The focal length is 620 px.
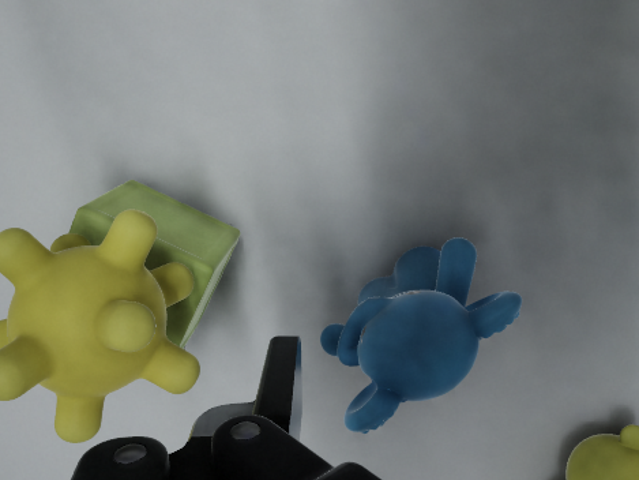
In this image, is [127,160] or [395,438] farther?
[395,438]

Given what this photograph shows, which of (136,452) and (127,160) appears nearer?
(136,452)

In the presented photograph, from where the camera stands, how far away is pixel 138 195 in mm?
265

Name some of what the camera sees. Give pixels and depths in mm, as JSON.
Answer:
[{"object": "yellow spiky toy", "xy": [78, 323], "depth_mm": 182}, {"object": "blue toy", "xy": [436, 351], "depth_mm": 203}]

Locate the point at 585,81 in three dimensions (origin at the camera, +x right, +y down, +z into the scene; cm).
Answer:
(11.0, -6.5, 25.6)

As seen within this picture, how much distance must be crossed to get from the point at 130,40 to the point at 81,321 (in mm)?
134

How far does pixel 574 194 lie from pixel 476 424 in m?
0.121

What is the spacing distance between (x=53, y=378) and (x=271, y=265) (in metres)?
0.120

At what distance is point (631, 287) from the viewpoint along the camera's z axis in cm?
28.0

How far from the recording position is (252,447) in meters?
0.103

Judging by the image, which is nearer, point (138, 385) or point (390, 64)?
point (390, 64)

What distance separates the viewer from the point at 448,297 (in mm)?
218

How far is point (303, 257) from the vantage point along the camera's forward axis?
0.286m

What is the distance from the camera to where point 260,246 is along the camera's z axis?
28.5 cm

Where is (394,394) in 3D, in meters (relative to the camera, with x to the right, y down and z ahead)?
(0.025, 0.052, 0.210)

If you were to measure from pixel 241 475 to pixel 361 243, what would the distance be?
190mm

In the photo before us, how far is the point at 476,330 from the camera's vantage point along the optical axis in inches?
8.28

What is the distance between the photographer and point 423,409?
30.5cm
